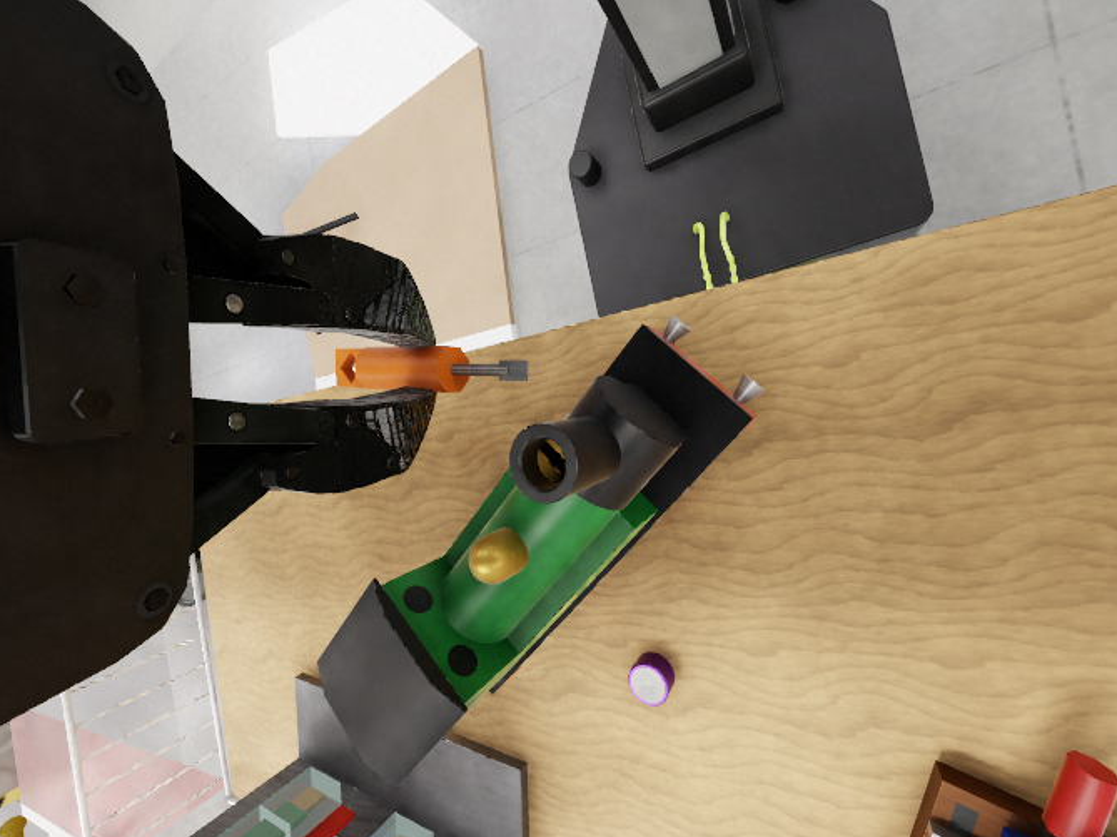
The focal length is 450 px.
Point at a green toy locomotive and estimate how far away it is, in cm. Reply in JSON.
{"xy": [401, 692], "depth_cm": 13.0}
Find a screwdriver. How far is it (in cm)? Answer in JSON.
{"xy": [448, 370], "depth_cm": 18.3}
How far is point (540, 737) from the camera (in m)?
0.23
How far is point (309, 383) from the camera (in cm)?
177.9
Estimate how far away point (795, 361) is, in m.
0.17
